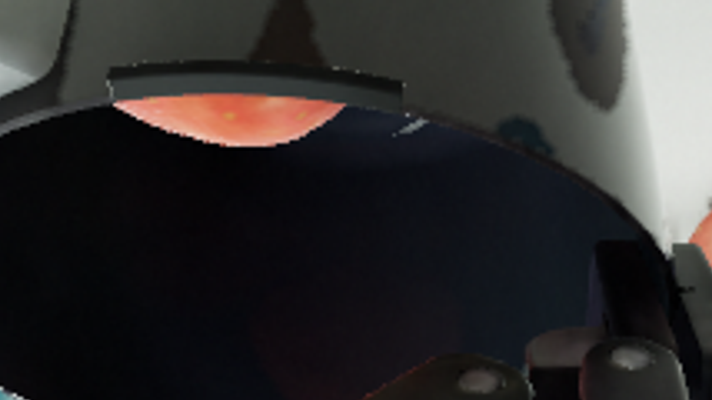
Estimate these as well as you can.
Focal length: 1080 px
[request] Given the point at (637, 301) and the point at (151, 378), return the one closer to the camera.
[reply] point at (637, 301)
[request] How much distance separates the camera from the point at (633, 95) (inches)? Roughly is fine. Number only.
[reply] 6
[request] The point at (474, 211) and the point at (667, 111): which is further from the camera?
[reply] point at (667, 111)
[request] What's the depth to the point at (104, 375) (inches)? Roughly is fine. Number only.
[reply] 8
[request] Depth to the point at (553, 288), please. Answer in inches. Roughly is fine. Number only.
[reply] 8
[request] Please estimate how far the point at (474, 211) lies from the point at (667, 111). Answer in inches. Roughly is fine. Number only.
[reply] 6
